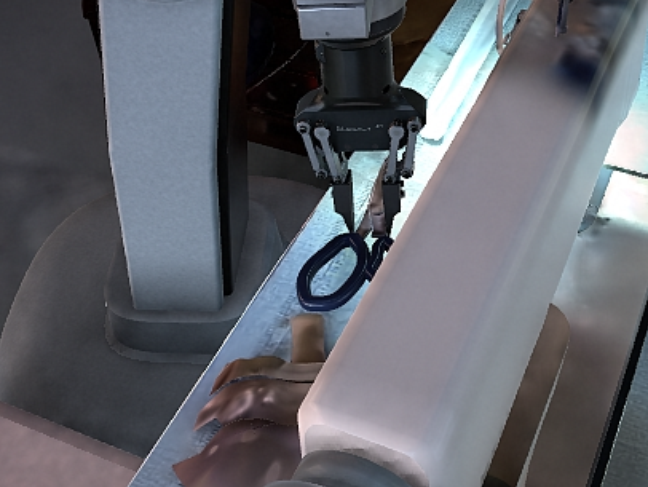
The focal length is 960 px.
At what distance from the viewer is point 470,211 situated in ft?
1.649

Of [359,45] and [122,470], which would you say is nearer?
[359,45]

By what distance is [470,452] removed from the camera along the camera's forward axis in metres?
0.458

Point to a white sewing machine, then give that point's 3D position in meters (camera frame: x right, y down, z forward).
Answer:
(428, 439), at (0.045, 0.084, 0.412)

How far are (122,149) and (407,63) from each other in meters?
0.430

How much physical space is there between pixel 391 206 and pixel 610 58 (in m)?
0.196

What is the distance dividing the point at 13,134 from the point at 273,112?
30.76 inches

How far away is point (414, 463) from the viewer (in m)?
0.416

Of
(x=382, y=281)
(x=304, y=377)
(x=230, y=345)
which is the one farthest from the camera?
(x=230, y=345)

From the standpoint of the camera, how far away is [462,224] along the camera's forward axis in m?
0.497

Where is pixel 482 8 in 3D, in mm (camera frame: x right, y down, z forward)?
(174, -257, 1043)

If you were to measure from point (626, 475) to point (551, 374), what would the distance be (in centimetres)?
13.9

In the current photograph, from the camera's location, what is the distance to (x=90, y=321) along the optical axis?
53.68 inches

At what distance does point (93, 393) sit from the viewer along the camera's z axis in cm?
128.3

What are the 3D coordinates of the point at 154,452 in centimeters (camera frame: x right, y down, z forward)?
(-12.1, 14.9, 69.3)

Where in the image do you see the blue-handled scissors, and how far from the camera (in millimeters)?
(375, 225), 741 millimeters

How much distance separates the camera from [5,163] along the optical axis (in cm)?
202.5

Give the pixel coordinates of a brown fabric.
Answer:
[265, 366]

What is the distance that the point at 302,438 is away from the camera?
0.451m

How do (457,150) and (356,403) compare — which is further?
(457,150)
